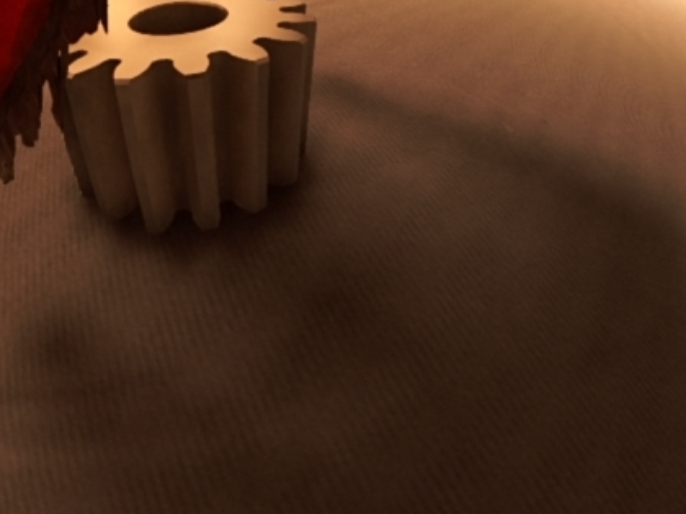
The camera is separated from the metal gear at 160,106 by 5.5 cm.
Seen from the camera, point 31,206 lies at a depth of 6.6 cm.
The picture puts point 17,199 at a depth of 6.6 cm.
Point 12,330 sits 5.1 cm from the camera.
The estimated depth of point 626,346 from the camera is 6.1 cm.
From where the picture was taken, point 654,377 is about 5.7 cm away.
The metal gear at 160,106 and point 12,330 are 3.7 cm apart.
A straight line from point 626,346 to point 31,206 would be 9.9 cm long.
